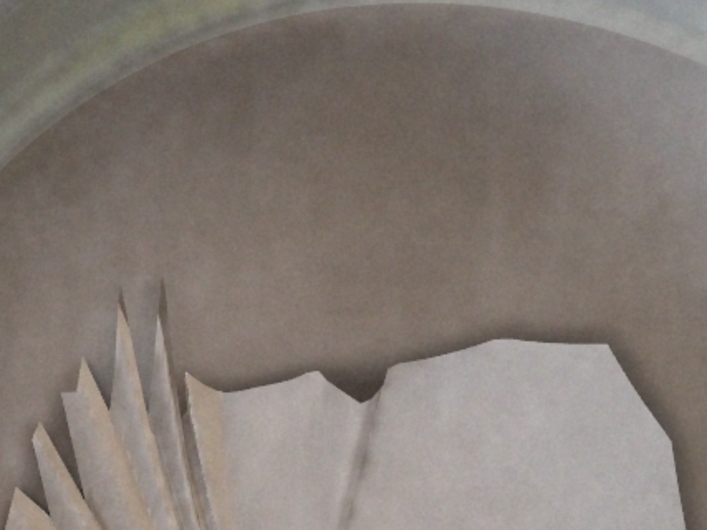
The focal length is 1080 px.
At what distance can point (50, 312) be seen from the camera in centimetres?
13.4

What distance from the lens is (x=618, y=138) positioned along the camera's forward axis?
143 millimetres

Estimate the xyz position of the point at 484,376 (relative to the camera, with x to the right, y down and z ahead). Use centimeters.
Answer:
(2.3, 2.0, 19.4)

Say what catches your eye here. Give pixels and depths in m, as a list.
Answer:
- white folded insert (457,474): 0.208 m

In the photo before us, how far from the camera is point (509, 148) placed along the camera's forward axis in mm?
149

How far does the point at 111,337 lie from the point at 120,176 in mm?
39

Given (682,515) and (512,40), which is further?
(682,515)

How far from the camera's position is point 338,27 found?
12.5 cm

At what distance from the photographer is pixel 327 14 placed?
0.401 feet

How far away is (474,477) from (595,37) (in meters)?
0.103

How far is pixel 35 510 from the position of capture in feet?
0.537

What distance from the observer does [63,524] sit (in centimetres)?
17.4

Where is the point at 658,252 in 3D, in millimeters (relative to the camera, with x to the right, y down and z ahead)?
(44, -2, 156)

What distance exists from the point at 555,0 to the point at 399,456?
113 mm

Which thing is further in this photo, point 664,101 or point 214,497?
point 214,497

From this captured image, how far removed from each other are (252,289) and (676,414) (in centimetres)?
7.2

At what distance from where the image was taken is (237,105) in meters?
0.129

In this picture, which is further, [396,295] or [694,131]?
[396,295]
